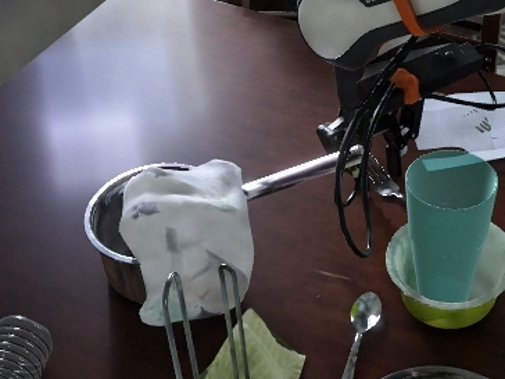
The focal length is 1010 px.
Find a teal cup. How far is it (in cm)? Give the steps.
Location: (441, 215)
Opposite edges: (409, 226), (489, 226)
Size in the image = 489 - 409 = 80 px
Physical size: about 7.7 cm
Depth = focal length * physical size / size in the image = 1010 * 7.7 / 80 = 97.2 cm
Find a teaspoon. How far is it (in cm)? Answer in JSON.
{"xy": [372, 306], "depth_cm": 106.4}
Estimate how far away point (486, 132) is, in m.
1.280
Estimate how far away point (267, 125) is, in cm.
130.0
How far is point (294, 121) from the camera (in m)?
1.306
